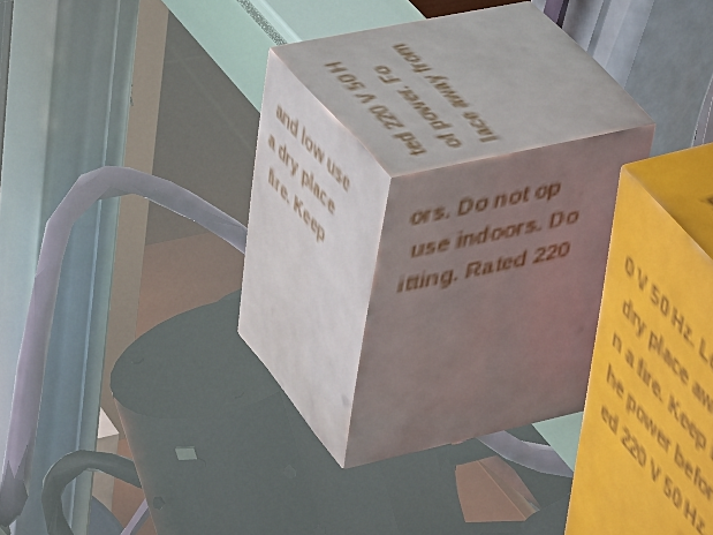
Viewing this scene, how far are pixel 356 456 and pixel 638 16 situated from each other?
36.9 centimetres

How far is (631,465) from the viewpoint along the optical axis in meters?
0.56

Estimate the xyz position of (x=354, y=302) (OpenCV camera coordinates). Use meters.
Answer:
(0.000, 0.007, 0.625)

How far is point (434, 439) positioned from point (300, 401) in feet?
0.09

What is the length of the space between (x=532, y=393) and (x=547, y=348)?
0.43 inches

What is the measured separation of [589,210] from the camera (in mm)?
635

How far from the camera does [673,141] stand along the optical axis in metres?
1.02

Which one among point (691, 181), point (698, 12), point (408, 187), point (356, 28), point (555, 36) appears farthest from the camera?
point (698, 12)

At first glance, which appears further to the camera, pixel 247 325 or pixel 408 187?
pixel 247 325

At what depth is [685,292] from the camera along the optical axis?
1.746 ft

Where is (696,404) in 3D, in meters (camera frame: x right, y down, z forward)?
(0.055, 0.022, 0.536)

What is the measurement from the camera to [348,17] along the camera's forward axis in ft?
2.56

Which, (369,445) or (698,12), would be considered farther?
(698,12)

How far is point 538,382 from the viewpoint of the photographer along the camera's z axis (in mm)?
656

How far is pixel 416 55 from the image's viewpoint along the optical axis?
63.9 cm

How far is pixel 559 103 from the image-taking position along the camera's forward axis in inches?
24.86

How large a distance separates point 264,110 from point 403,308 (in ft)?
0.17
